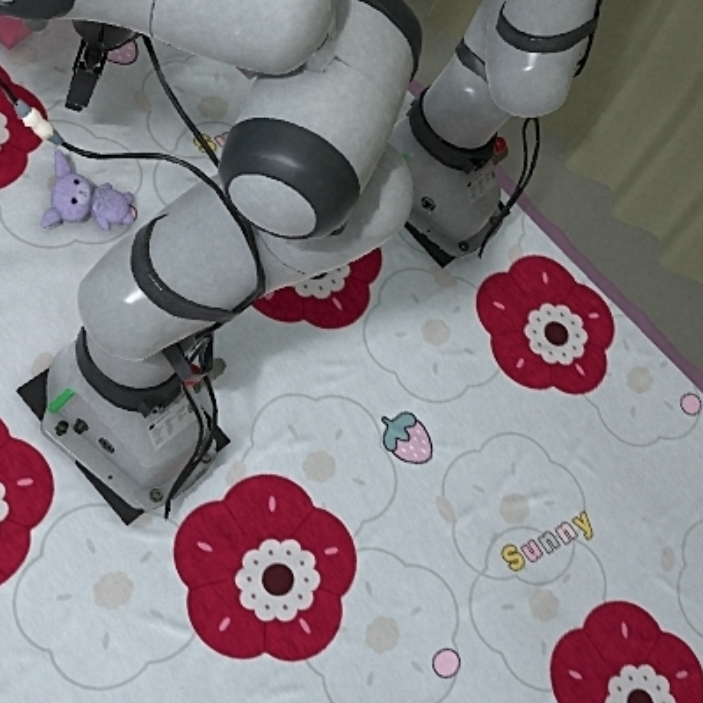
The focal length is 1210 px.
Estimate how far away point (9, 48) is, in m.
1.662
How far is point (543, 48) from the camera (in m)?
1.439
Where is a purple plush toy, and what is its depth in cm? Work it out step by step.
Location: (106, 210)
Edge pixels: (52, 188), (130, 204)
Apparent span = sqrt((130 - 52)^2 + (204 - 188)^2) = 80 px
Actual span: about 10.3 cm
Distance = focal length * actual span / apparent span = 1210 * 10.3 / 80 = 155.8 cm
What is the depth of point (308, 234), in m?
0.872
